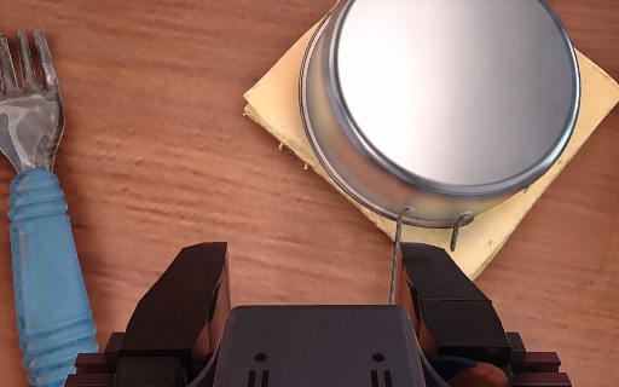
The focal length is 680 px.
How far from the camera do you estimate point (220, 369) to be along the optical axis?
9.2cm

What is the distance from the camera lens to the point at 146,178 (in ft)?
0.788

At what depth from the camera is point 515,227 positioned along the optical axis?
25.3 centimetres

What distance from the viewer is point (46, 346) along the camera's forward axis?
0.208 m

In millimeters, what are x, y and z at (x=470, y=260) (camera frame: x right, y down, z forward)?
(56, 23, 236)

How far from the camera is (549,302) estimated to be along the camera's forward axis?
248mm

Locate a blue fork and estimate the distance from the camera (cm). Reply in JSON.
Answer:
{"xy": [45, 253], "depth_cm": 21.2}

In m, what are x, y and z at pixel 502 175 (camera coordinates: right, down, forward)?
(0.061, -0.006, 0.217)

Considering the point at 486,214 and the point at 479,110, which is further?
the point at 486,214

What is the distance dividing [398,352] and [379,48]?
0.144 metres

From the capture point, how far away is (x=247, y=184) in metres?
0.244

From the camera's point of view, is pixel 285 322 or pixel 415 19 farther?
pixel 415 19

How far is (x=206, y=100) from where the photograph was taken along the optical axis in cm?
24.9

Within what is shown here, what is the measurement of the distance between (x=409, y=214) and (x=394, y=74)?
0.049 meters

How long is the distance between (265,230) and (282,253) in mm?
10

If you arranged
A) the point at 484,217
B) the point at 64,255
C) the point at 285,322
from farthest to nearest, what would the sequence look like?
the point at 484,217 > the point at 64,255 > the point at 285,322

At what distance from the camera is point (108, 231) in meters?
0.234
